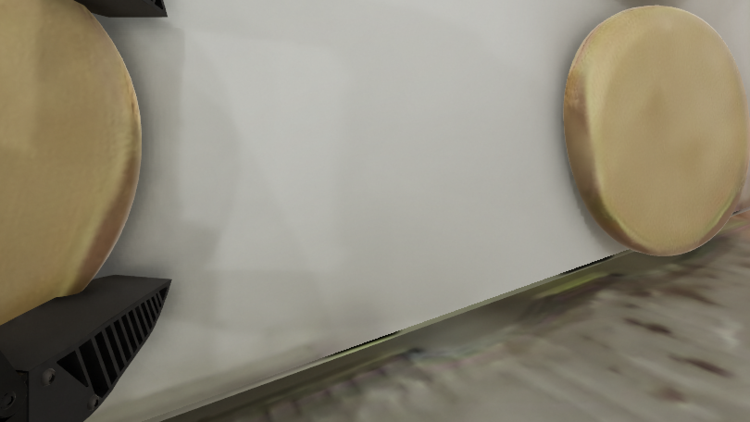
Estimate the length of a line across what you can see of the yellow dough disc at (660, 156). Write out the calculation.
Real size ≈ 14.4 cm
Opposite edges: (642, 6), (673, 255)
Size in the image = √((673 − 642)² + (255 − 6)²) = 251 px
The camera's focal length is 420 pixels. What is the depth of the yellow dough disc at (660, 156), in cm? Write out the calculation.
Distance = focal length × real size / size in the image = 420 × 14.4 / 251 = 24.1 cm
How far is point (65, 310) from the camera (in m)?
0.126
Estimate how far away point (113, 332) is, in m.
0.123
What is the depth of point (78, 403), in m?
0.110
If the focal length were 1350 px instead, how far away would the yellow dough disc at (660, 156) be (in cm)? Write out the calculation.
Distance = focal length × real size / size in the image = 1350 × 14.4 / 251 = 77.5 cm
